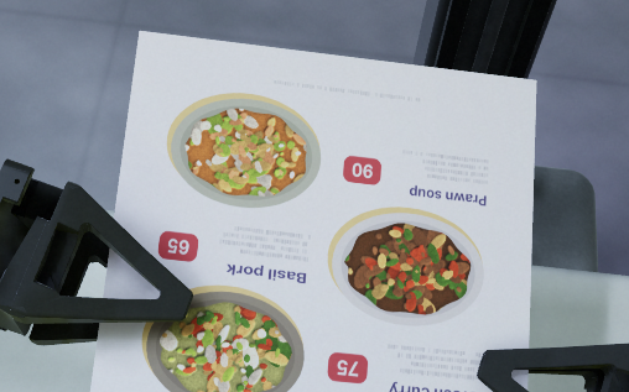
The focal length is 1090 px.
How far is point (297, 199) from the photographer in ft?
1.800

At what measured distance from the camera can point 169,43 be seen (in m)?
0.565

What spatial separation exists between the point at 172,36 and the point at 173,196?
8.7 centimetres

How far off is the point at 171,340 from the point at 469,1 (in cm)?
54.2

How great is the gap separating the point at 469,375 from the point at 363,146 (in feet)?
0.416

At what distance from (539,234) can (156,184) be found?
96.0 centimetres

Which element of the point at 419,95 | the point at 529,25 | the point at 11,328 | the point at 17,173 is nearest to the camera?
the point at 17,173

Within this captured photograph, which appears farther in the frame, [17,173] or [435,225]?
[435,225]

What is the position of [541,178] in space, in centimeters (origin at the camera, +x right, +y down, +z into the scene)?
(30.2, -2.3, 147.3)

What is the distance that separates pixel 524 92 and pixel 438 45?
46.6 cm

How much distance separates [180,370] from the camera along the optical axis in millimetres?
517

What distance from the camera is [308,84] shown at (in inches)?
22.34

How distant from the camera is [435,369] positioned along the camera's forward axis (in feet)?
1.743

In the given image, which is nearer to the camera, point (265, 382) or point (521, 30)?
point (265, 382)

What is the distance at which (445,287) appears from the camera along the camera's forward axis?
54.4 centimetres

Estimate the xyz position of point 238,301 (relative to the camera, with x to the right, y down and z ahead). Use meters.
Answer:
(-0.037, 0.051, 0.530)

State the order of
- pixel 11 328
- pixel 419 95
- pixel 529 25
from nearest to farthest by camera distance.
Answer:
pixel 11 328
pixel 419 95
pixel 529 25

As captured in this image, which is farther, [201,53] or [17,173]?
[201,53]

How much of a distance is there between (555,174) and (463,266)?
3.167 ft

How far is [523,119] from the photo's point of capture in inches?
22.65

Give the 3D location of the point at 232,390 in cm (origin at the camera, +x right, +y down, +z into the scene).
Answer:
(-3.9, 9.3, 51.7)

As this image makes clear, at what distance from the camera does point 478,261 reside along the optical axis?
55.0cm

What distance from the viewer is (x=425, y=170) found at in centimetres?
56.1
